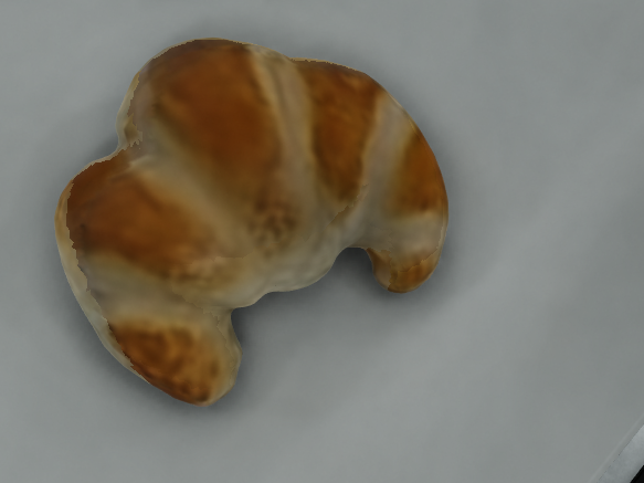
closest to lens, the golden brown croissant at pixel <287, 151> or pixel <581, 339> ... The golden brown croissant at pixel <287, 151>
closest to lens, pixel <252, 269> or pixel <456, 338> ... Pixel <252, 269>
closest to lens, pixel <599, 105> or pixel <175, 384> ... Pixel <175, 384>
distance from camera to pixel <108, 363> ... 23 cm
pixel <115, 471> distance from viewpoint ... 22 cm
